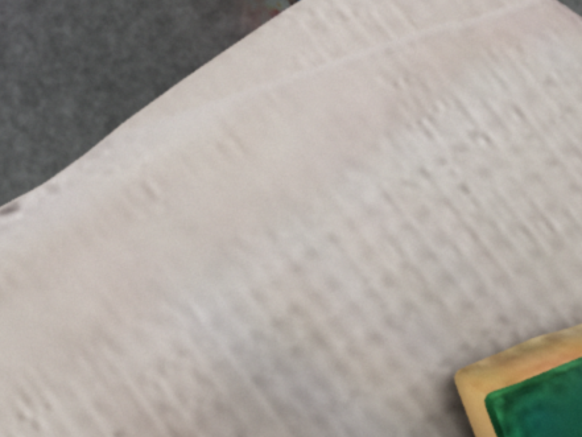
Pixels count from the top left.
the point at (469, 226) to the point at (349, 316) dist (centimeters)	5.4
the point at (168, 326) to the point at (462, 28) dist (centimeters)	15.3
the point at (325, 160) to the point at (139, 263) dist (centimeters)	7.6
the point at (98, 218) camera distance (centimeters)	19.8
